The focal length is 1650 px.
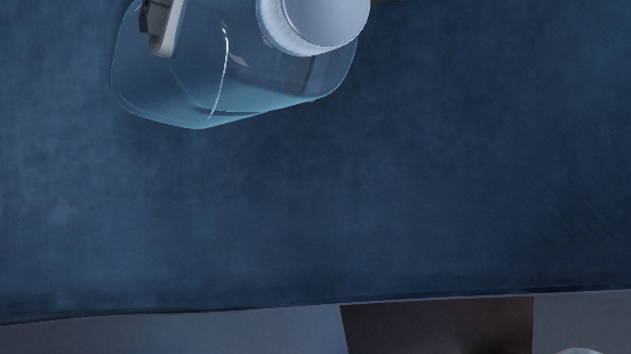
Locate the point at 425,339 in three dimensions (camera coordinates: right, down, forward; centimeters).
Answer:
(8.4, 12.4, 125.7)

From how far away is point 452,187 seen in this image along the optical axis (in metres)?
0.746

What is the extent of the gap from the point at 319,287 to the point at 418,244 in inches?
1.97

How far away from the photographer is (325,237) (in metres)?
0.727

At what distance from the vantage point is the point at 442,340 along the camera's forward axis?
1260mm

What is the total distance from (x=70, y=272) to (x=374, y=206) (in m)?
0.139

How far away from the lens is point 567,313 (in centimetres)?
158.3

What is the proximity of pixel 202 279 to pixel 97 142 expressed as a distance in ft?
0.245

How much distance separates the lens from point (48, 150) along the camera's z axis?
2.293 ft

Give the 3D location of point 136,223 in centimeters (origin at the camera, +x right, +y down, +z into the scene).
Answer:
(-7.7, 2.0, 70.5)

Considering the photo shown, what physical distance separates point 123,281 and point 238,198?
0.207 ft

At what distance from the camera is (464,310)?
126.8 cm

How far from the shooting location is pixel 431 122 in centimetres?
74.8

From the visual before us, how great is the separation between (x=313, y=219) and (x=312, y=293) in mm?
33

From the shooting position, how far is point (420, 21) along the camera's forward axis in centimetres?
75.3

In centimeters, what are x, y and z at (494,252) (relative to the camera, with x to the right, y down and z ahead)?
(8.1, 3.4, 74.7)

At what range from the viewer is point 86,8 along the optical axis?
71.2 cm
